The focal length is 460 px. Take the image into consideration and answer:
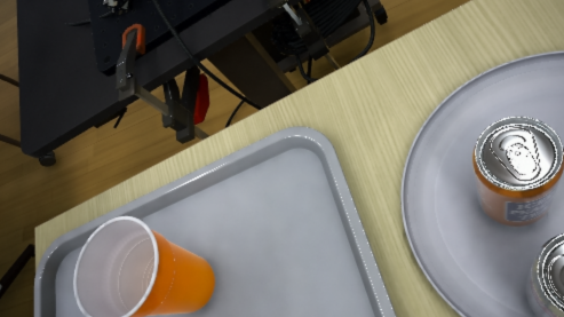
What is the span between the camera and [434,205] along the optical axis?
423 millimetres

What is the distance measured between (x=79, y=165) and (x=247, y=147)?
1414 millimetres

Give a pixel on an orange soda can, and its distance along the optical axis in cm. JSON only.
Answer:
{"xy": [511, 171], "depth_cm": 30.9}

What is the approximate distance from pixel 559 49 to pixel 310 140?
9.93 inches

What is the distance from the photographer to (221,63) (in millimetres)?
657

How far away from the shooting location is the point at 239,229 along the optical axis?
1.629 feet

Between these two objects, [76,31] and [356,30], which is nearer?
[76,31]

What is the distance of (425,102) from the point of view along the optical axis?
466 millimetres

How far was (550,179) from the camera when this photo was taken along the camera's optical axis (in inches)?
11.60

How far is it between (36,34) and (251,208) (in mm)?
447

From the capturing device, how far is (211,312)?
475mm

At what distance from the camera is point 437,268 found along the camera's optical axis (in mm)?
398

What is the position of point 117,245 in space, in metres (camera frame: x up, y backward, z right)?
(-0.084, -0.441, -0.159)

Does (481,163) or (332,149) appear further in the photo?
(332,149)

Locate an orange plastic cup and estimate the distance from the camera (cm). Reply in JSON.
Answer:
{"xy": [111, 256], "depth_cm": 44.1}

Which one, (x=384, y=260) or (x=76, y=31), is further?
(x=76, y=31)

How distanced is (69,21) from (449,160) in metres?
0.553

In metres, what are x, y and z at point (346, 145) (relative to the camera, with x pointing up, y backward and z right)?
(0.013, -0.485, 0.068)

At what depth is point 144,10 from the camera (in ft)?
1.881
